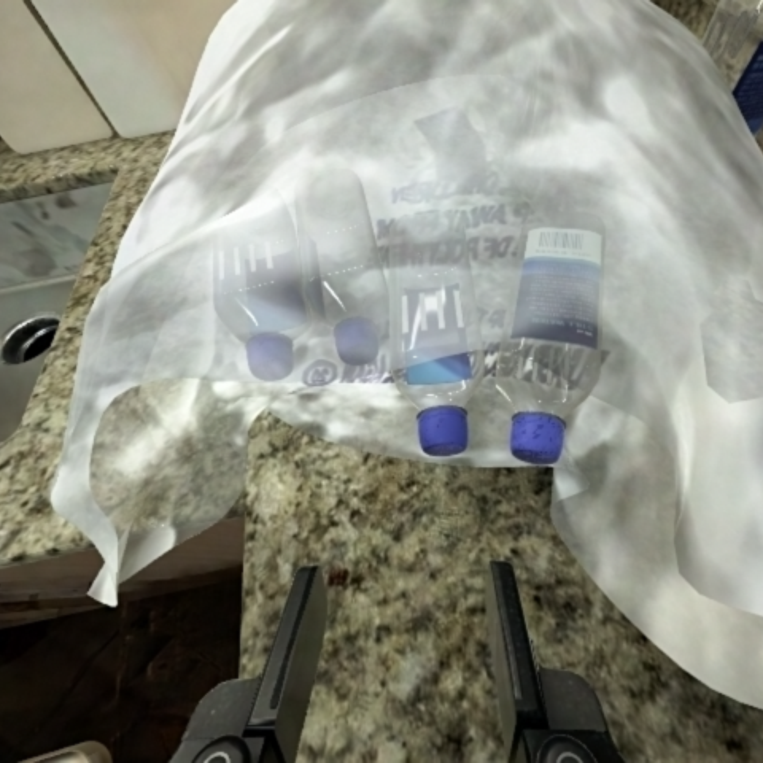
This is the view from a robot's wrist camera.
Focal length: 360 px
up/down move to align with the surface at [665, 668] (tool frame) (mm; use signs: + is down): +110
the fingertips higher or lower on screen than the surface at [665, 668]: higher
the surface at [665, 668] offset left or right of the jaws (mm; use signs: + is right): +129
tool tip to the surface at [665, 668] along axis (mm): 30
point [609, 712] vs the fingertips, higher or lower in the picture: lower
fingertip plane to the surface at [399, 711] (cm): 2.1
